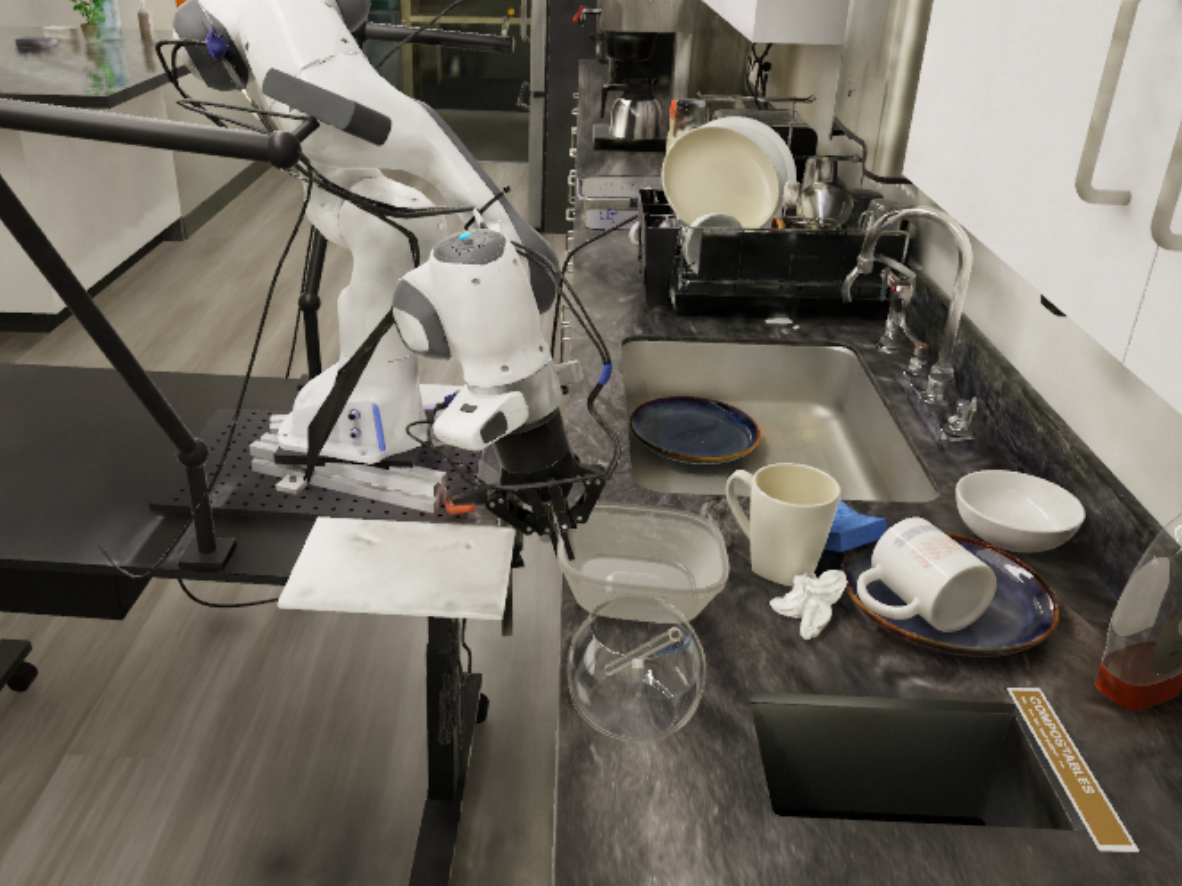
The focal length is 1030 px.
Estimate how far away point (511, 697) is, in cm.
220.6
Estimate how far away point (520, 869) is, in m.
1.817
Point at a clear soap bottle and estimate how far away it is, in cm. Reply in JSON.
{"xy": [1154, 636], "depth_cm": 91.3}
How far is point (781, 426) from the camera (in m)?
1.790
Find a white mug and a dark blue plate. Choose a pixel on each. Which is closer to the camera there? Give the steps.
White mug: at (965, 585), depth ≈ 102.6 cm
Dark blue plate: at (659, 418), depth ≈ 176.0 cm
Compare the depths: 102.6 < 176.0
Answer: white mug
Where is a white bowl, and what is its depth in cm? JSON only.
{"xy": [1022, 509], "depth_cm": 124.7}
